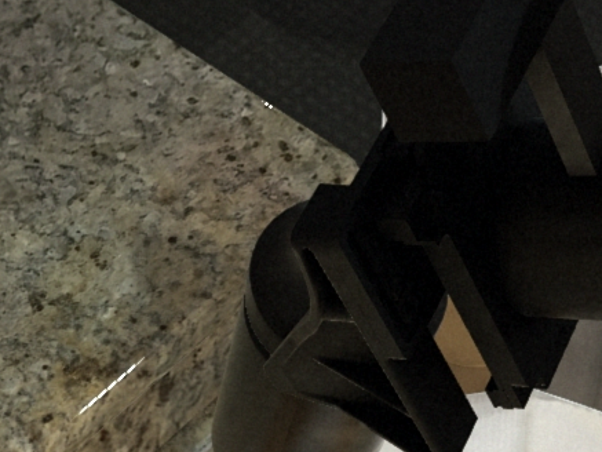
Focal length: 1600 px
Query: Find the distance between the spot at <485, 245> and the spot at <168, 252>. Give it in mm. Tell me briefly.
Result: Straight line: 634 mm.
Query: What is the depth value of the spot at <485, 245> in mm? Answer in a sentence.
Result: It's about 439 mm away.
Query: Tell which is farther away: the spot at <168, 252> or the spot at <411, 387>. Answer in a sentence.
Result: My answer is the spot at <168, 252>.
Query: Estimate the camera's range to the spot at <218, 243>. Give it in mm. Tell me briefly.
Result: Depth: 1060 mm.
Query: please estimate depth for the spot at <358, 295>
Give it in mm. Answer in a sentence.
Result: I'd say 426 mm.
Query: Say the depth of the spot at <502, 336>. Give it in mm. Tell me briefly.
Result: 448 mm from the camera.
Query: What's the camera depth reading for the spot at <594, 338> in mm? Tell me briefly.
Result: Depth: 1018 mm.
